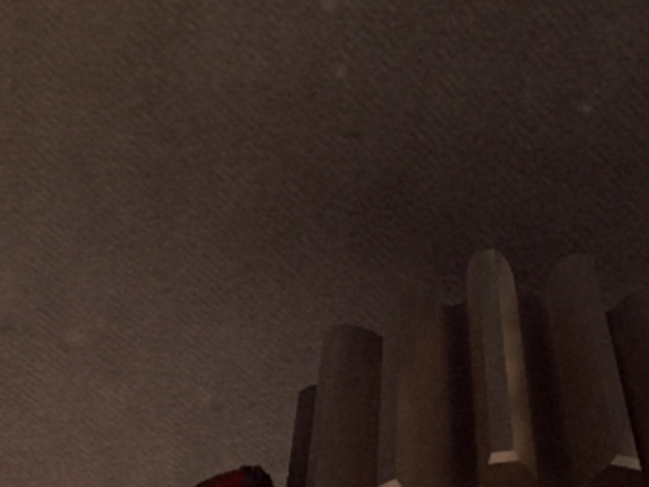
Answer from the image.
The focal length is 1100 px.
Along the viewing direction, how far away is point (4, 0)? Roughly is fine. Tell me briefly.
I'd say 5in.
Along the viewing direction, how far away is point (617, 72)? Roughly is fine. Tell me briefly.
I'd say 5in.
Along the viewing direction, how far away is point (149, 412)? Roughly is fine. Tell me briefly.
I'd say 7in.
Along the viewing direction, how far away is point (499, 418)? Roughly is fine. Tell me briefly.
I'd say 3in.
